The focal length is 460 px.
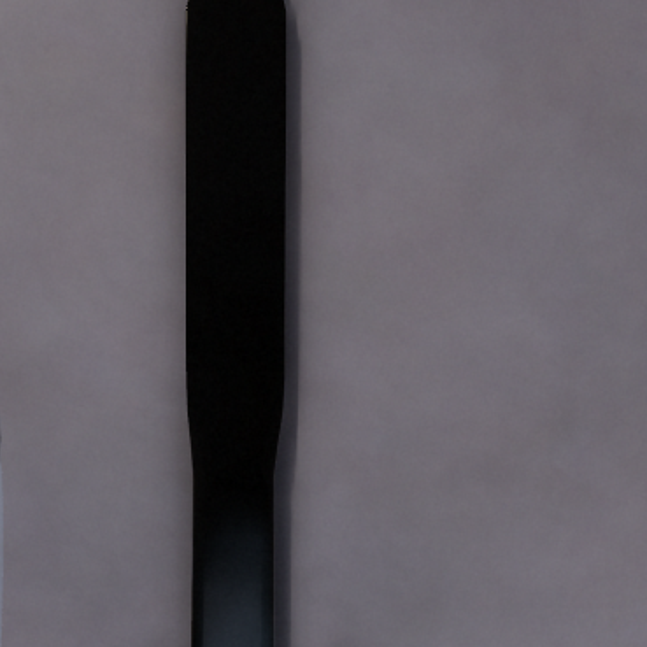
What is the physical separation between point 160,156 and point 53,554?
2.94 inches

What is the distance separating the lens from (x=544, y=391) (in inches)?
3.48

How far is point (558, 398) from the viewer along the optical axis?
0.292ft

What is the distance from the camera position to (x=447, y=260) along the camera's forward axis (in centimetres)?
8.4

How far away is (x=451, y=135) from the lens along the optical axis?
0.273 ft

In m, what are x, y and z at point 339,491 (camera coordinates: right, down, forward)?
(0.001, 0.032, 0.084)

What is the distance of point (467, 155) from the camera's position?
8.4cm

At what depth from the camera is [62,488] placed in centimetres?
7.5

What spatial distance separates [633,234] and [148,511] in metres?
0.10

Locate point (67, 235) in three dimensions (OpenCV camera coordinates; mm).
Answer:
(-45, -14, 74)

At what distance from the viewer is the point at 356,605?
3.36 inches

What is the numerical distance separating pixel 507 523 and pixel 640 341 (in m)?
0.04

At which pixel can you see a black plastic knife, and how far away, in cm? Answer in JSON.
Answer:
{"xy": [225, 239], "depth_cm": 7.5}

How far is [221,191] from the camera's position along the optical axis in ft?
0.24

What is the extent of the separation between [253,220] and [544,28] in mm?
57
